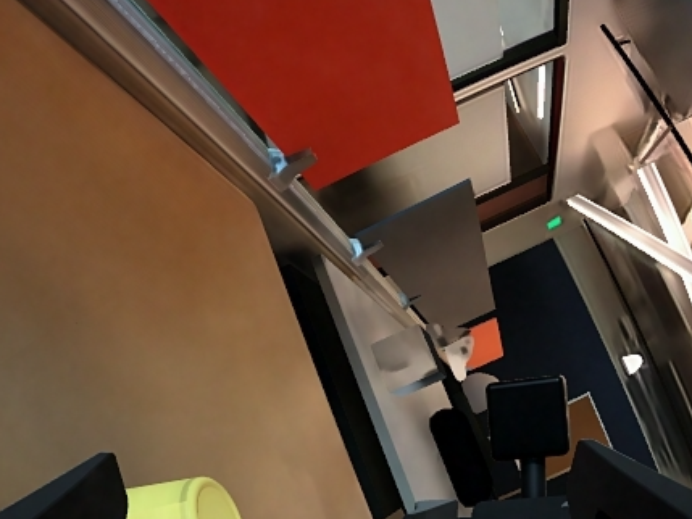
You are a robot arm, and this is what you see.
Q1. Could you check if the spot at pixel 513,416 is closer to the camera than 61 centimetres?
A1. yes

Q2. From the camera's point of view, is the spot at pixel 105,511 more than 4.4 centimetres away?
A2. yes

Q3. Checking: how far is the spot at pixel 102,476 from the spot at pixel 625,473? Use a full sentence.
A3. The spot at pixel 102,476 and the spot at pixel 625,473 are 9.0 centimetres apart.

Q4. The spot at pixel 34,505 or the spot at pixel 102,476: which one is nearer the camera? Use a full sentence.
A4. Comparing the spot at pixel 34,505 with the spot at pixel 102,476, the nearer to the camera is the spot at pixel 34,505.

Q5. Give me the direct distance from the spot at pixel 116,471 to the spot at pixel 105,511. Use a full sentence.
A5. Taking depth into account, the spot at pixel 116,471 and the spot at pixel 105,511 are 1.0 centimetres apart.

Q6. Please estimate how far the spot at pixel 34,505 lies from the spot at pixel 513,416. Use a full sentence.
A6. Measured point to point, the spot at pixel 34,505 and the spot at pixel 513,416 are 26.2 centimetres apart.

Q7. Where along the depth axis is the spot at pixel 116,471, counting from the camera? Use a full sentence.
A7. From where the picture was taken, the spot at pixel 116,471 is about 10.7 centimetres away.

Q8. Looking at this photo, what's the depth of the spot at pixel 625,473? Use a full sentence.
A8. The camera sees the spot at pixel 625,473 at a depth of 8.8 centimetres.

